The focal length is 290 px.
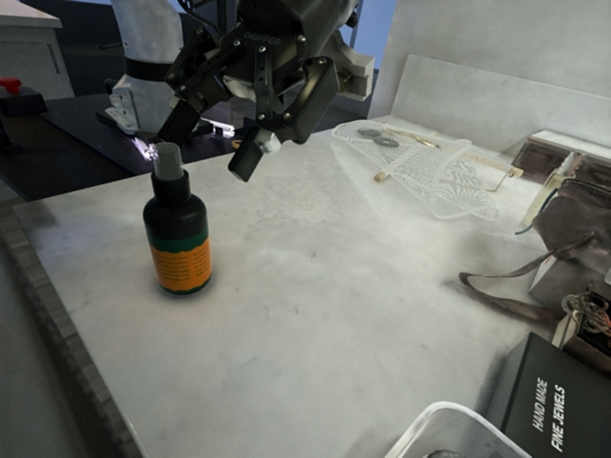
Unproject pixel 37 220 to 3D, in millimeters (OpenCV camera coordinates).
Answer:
(-277, -9, 304)

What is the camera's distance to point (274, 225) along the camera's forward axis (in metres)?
0.351

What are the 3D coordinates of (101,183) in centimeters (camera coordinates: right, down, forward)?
(-37.5, -8.3, 54.2)

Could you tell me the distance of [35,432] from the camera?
113 millimetres

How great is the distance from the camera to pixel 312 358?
22.4cm

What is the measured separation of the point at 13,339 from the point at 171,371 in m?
0.088

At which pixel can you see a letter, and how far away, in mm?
(594, 150), 536 mm

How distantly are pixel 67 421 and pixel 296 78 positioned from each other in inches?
11.17

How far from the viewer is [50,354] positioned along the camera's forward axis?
0.827ft

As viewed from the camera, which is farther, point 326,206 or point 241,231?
point 326,206

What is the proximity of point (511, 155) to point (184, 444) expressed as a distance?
2.649ft

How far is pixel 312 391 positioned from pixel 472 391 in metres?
0.121

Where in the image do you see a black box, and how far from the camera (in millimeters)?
[496, 404], 201 millimeters

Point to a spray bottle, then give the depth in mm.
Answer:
(181, 244), 216 mm

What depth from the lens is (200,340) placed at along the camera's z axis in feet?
0.733

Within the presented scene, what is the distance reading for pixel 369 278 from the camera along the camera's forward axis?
0.987 ft

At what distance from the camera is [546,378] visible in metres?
0.199

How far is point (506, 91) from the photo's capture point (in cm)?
64.8

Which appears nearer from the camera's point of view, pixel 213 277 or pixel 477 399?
pixel 477 399

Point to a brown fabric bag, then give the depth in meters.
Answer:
(572, 215), 0.288 meters
